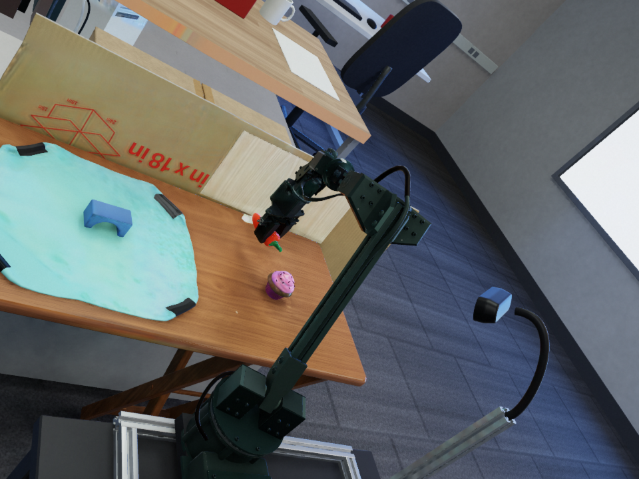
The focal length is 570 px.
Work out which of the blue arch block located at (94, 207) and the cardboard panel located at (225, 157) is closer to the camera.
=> blue arch block
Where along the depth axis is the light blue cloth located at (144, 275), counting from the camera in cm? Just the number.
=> 79.2
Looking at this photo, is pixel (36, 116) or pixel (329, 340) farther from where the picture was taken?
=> pixel (329, 340)
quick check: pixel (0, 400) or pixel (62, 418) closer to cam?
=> pixel (62, 418)
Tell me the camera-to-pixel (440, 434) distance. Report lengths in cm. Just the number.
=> 233.2
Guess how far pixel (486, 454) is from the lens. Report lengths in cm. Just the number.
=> 245.8
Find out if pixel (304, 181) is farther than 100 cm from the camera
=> no
